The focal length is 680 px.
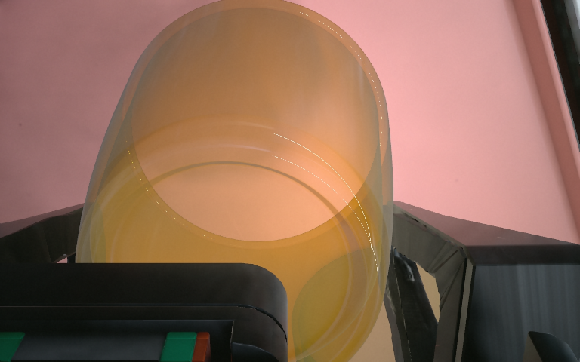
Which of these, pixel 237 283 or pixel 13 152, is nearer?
pixel 237 283

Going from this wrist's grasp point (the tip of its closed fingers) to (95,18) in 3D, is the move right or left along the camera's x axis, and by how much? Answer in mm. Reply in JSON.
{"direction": "left", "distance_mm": 57}

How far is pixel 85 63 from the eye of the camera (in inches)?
9.71

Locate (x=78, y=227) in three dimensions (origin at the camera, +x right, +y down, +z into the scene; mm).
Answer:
(-50, 11, 160)

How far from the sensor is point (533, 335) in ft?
0.293

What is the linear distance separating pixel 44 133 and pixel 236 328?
197mm

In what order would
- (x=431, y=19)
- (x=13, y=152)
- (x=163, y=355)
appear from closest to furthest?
(x=163, y=355)
(x=431, y=19)
(x=13, y=152)

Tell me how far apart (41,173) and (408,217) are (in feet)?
0.568

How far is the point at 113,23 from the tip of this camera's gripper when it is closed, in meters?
0.102

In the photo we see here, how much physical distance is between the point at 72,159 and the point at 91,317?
188 mm

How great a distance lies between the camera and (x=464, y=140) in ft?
0.860

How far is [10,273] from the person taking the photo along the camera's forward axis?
10.0 cm

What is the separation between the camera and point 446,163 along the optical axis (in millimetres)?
267

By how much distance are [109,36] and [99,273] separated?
160 mm

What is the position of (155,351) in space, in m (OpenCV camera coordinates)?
(-0.017, 0.022, 0.088)

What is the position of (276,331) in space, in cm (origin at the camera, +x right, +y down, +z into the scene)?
(-0.2, 2.1, 9.3)

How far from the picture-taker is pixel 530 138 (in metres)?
0.261

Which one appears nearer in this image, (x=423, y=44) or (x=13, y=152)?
(x=423, y=44)

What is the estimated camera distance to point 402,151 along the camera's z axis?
0.868ft

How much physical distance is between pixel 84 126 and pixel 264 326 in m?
0.189

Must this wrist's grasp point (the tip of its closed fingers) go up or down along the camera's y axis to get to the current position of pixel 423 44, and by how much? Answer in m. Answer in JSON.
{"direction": "up", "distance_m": 0.062}

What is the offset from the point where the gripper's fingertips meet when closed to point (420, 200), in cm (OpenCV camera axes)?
(6.5, -0.5, 9.3)

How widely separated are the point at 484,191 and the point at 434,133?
35 mm

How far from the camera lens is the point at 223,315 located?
9.1cm

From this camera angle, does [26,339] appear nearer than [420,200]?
Yes

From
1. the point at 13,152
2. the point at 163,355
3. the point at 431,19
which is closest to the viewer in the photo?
the point at 163,355

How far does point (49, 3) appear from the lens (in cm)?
23.6
